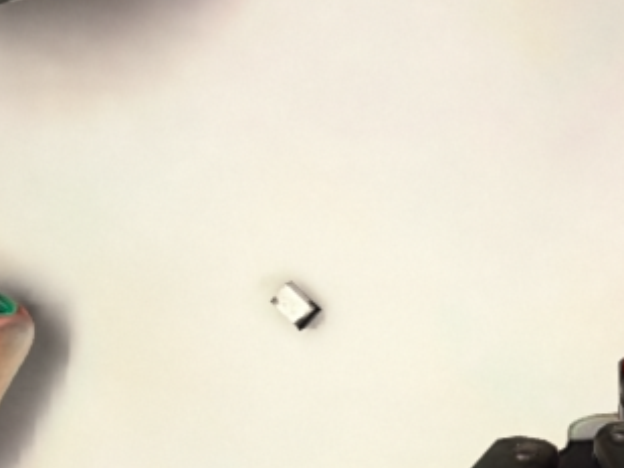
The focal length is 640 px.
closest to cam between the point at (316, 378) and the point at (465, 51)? point at (465, 51)
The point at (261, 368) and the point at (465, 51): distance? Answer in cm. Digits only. 17
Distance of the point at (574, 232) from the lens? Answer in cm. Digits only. 24
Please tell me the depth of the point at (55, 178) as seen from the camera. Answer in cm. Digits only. 36
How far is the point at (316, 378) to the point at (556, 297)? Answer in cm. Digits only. 12
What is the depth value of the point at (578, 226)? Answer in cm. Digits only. 24
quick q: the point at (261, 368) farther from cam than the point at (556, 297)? Yes
